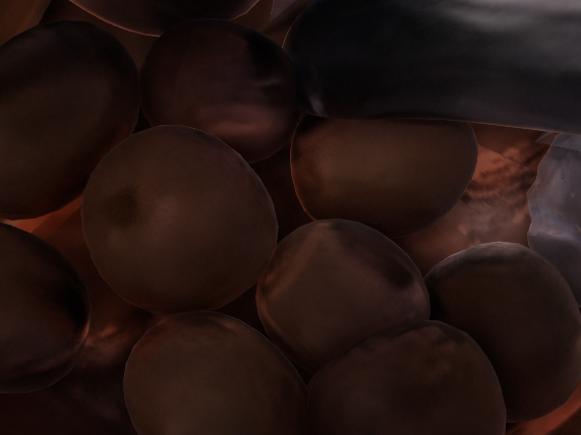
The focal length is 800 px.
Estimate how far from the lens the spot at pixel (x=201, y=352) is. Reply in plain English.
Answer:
From the lens, the spot at pixel (x=201, y=352) is about 174 mm away.
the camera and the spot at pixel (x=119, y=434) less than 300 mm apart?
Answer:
Yes.
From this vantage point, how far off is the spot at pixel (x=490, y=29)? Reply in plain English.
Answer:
The estimated depth of the spot at pixel (x=490, y=29) from the camera is 182 mm.
